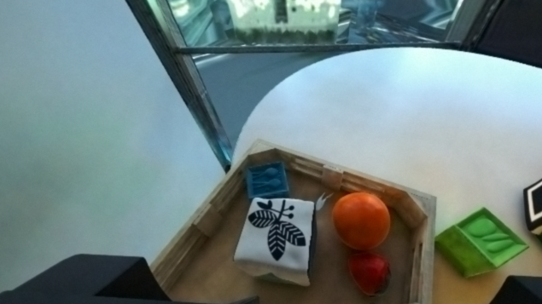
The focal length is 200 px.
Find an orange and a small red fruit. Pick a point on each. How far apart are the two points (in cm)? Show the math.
Orange: at (362, 232), depth ≈ 22.6 cm
Small red fruit: at (369, 264), depth ≈ 22.4 cm
Difference across the image ≈ 3.7 cm
Depth difference = 22.6 − 22.4 = 0.2 cm
Distance = √(difference across the image² + depth difference²) = √(3.7² + 0.2²) = 3.7 cm
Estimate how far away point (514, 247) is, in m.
0.225
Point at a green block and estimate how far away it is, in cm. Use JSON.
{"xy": [471, 245], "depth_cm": 23.2}
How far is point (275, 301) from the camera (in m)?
0.238
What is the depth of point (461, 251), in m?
0.244
